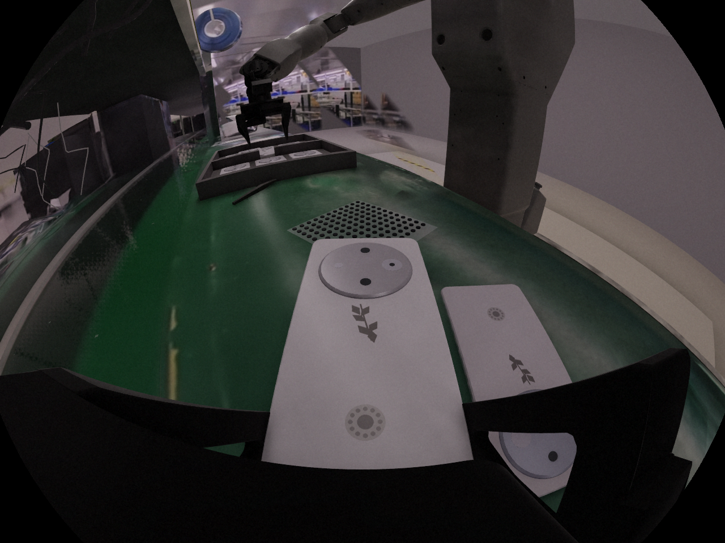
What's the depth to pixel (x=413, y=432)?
about 7.9 cm
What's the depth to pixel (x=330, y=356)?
about 10.7 cm
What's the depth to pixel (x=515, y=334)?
about 15.8 cm
